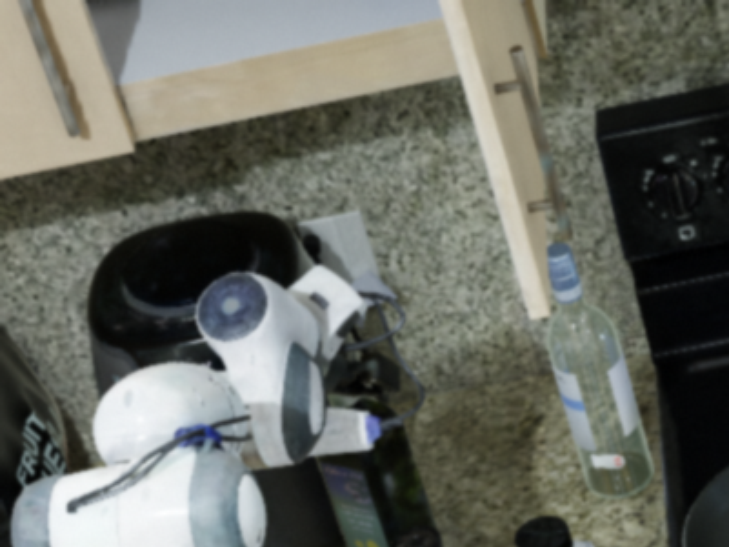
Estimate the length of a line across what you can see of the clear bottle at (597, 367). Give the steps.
True span ≈ 7.4 cm
Endpoints: (556, 379), (625, 360)
Span in pixels = √((625 − 556)² + (379 − 360)²) = 72 px
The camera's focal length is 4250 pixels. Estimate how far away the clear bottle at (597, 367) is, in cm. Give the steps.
Distance = focal length × true span / span in pixels = 4250 × 7.4 / 72 = 436.8 cm
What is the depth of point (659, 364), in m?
4.531
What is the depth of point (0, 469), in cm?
439.5
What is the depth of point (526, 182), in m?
3.763
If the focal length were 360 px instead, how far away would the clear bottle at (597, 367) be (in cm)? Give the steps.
Distance = focal length × true span / span in pixels = 360 × 7.4 / 72 = 37.0 cm
